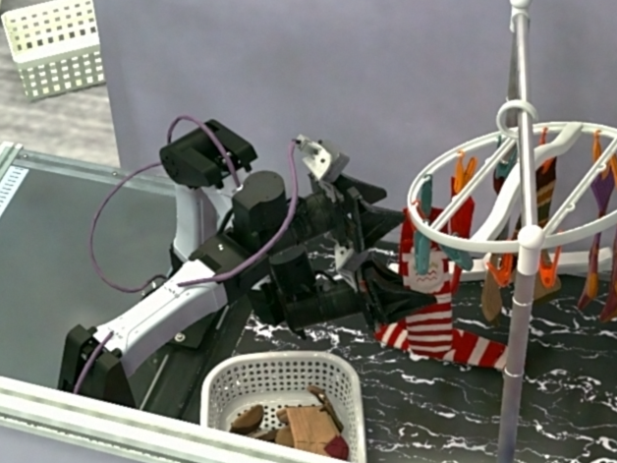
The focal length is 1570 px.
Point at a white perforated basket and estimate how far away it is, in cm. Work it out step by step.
Pixel: (354, 397)
Edge pixels: (208, 375), (363, 413)
Size in pixels = √((363 − 208)² + (413 − 375)²) = 160 px
Real size ≈ 25.1 cm
Depth = focal length × real size ÷ size in pixels = 1570 × 25.1 ÷ 160 = 246.3 cm
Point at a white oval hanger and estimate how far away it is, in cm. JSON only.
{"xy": [419, 226], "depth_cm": 211.7}
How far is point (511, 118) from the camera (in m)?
2.365
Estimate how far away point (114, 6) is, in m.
2.641
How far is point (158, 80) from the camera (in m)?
2.729
